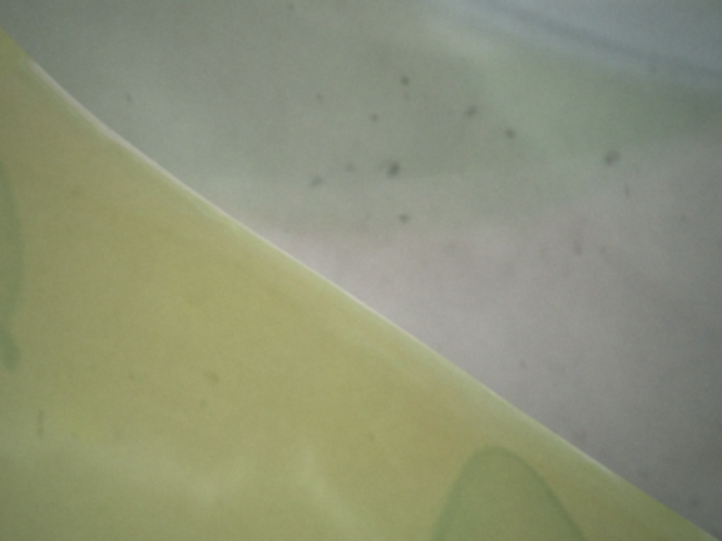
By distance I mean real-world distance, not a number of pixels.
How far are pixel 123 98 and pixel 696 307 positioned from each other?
0.377 feet

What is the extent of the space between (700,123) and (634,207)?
2.0 centimetres

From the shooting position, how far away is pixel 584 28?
0.221 meters

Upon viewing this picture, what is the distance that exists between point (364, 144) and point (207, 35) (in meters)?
0.037

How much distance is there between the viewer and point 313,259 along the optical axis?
0.714ft

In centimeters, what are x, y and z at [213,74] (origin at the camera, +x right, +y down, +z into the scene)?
(-2.8, -3.8, 22.2)

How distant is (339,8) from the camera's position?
0.222 metres

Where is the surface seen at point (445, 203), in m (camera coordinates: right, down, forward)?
(0.016, -0.013, 0.218)

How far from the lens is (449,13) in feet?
0.728

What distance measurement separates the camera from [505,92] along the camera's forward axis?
22.0 cm

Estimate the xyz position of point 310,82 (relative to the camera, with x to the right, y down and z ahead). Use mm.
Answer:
(-10, -36, 221)

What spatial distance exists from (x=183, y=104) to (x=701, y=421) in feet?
0.372

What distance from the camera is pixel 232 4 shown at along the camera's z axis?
0.223 meters

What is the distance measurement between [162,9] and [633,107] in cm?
9.2

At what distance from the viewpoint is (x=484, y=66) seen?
22.1 centimetres

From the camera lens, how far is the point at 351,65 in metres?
0.221

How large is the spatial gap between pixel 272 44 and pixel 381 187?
35mm

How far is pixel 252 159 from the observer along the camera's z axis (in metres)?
0.220
